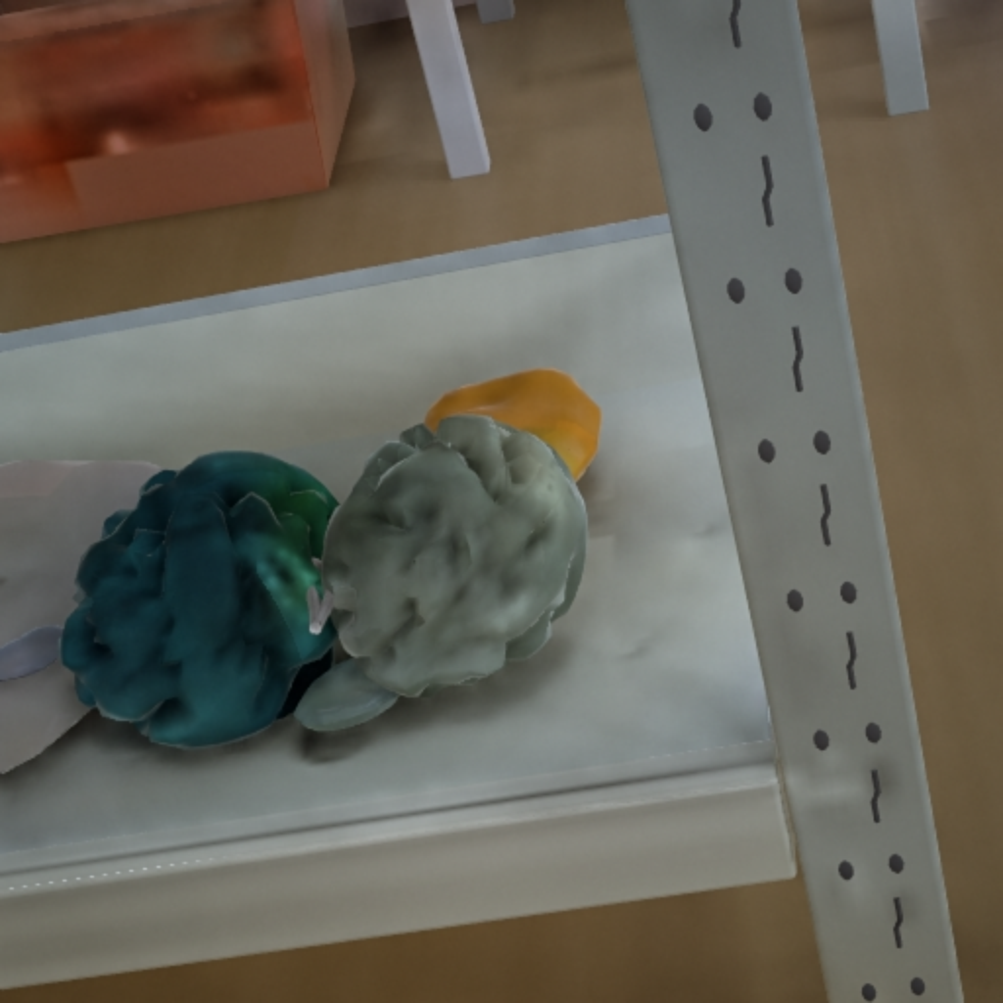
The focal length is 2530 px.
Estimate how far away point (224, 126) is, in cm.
276.6
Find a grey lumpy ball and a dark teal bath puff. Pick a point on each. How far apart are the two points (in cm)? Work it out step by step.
Grey lumpy ball: at (500, 514), depth ~ 93.5 cm
Dark teal bath puff: at (181, 578), depth ~ 96.6 cm
Gap across the image ~ 12.5 cm
Depth gap = 96.6 - 93.5 = 3.1 cm
Distance = sqrt(gap across the image**2 + depth gap**2) = sqrt(12.5**2 + 3.1**2) = 12.9 cm
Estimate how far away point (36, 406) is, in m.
1.29
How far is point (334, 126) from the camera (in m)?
2.88
